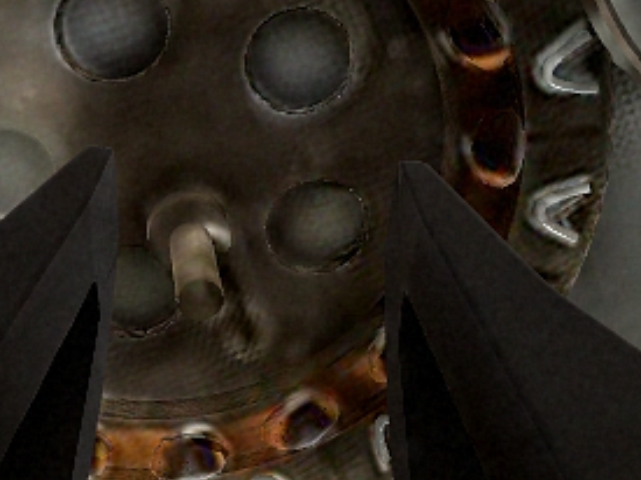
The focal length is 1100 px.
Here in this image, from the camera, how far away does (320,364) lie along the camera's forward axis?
226mm

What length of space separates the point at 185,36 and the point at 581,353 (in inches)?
5.34

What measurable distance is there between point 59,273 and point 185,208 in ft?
0.38

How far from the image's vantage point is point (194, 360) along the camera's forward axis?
225 millimetres

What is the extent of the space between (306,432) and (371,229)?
42 millimetres

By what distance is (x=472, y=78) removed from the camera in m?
0.20

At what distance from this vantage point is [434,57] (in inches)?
8.08

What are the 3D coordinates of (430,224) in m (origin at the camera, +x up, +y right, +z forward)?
(0.001, 0.009, 0.097)

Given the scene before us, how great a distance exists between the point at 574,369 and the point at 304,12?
14.1 cm

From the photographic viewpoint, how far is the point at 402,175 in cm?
11.2

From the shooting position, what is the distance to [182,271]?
0.616ft

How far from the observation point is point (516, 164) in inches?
8.06

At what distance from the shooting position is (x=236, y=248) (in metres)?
0.22

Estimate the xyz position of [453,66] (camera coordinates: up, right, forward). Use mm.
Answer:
(32, 24, 201)

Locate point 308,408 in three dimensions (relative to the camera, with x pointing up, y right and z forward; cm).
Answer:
(-3.3, -0.2, 22.1)

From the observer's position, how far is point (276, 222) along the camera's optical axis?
0.724 ft
